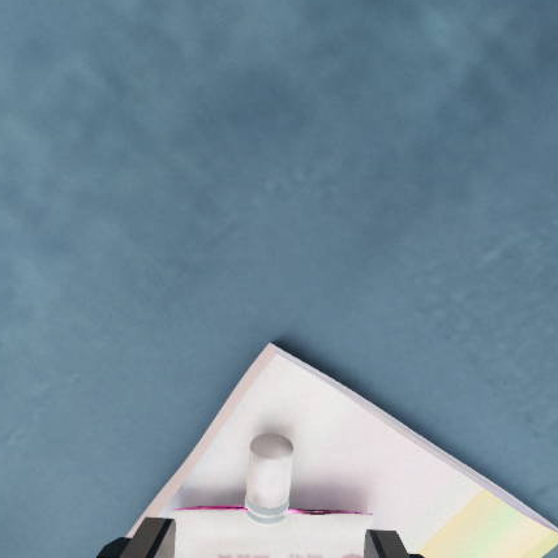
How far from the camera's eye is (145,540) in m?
0.126

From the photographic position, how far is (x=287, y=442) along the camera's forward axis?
0.224 m

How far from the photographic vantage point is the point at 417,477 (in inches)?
9.44

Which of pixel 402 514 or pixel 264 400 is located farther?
pixel 402 514

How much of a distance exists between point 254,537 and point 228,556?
13 mm

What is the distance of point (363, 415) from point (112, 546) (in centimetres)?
12.0

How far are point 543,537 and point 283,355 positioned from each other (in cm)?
13.9

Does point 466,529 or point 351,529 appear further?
point 466,529

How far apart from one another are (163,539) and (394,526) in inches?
5.89

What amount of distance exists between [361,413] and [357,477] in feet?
0.100

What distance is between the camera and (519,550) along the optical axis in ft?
0.837

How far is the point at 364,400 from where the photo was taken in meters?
0.234

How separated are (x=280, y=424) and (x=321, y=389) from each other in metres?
0.022

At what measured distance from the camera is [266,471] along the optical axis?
8.52 inches

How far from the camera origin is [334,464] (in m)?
0.238

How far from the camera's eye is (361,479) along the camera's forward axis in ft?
0.789

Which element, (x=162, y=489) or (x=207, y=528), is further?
(x=162, y=489)

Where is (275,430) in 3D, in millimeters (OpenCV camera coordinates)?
(-1, 60, 232)

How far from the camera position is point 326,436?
0.233 meters

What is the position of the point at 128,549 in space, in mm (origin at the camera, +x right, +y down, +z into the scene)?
(-31, 55, 122)

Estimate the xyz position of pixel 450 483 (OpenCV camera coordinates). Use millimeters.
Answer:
(69, 83, 241)
